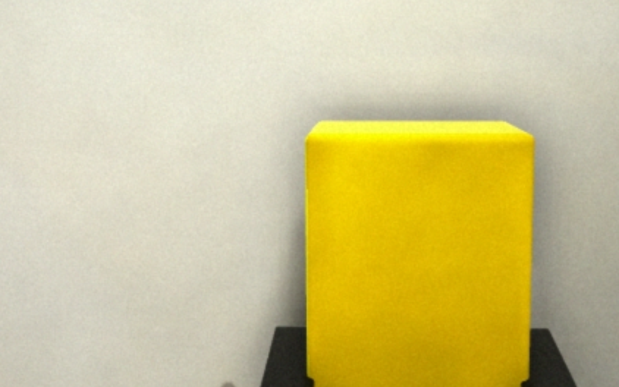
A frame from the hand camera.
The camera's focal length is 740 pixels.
The spot at pixel (398,182) closer than 8 inches to the lens?
Yes.
Depth of the yellow block @ (387,380) from the viewer?
Around 3.7 inches.
how far away is the spot at pixel (503,384) from the camera in this shot
Around 3.6 inches.
Quick one: depth of the spot at pixel (572,100)?
Around 4.5 inches.
